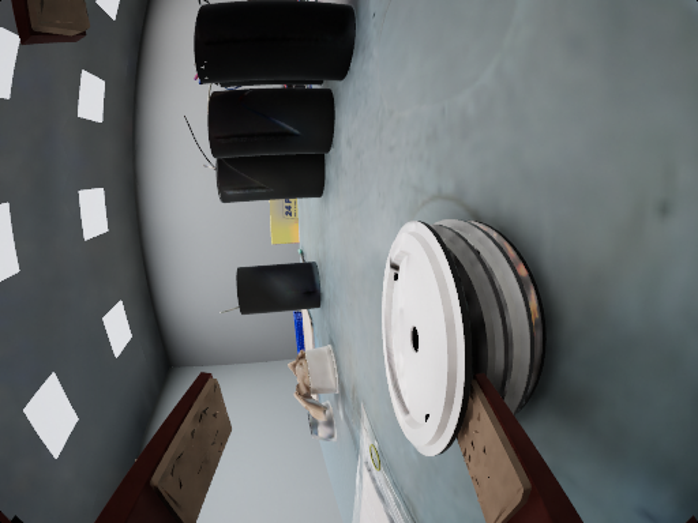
Query: Depth of the round white cap near [421, 391] from the viewer? Use a full sentence.
Result: Measured from the camera, the round white cap near [421, 391] is 104 mm away.
Query: Report the depth value at the point at [374, 499]. Use a full sentence.
Result: The range from the camera to the point at [374, 499] is 275 mm.
Query: The flat white rectangular sheet near [372, 485] is how far from the camera? Use a full sentence.
Result: The camera sees the flat white rectangular sheet near [372, 485] at a depth of 277 mm.
